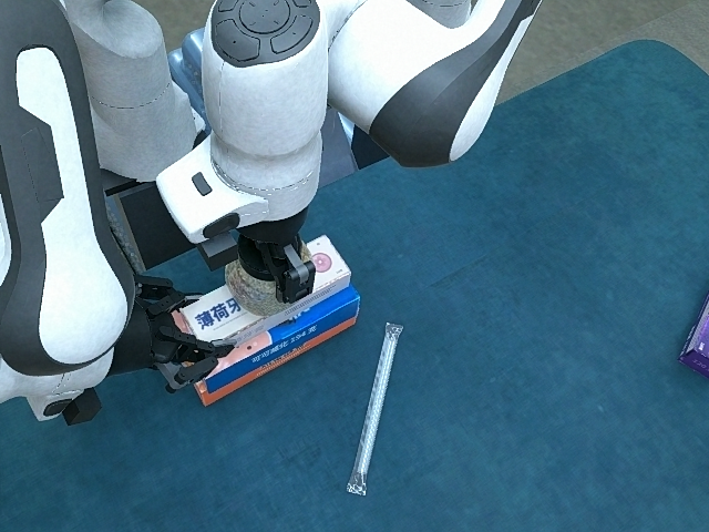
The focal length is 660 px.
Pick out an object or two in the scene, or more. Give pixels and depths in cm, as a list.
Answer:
- blue cookie box [281,343]: 78.2 cm
- clear plastic wrapped straw [378,387]: 85.0 cm

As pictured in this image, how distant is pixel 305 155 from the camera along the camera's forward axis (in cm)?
49.5

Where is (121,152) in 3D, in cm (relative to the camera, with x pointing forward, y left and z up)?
(92.5, 32.8, 16.0)

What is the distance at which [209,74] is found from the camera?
1.395ft

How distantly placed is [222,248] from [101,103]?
17.32 inches

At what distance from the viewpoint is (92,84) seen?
82.5cm

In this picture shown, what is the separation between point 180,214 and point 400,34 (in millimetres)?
214

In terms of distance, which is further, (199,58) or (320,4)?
(199,58)

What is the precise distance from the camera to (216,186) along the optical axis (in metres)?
0.515

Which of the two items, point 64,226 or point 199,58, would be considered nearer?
point 64,226

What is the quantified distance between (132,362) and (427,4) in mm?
705

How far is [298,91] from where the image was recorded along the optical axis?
424 mm

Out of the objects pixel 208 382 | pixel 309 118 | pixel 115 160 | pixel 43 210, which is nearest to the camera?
pixel 43 210

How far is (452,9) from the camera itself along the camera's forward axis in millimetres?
1016

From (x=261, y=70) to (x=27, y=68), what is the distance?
0.133 meters

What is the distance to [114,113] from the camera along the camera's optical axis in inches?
33.90

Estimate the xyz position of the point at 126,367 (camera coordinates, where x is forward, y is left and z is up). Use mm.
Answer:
(620, 214, -95)

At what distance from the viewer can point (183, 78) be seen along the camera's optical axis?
114.3cm
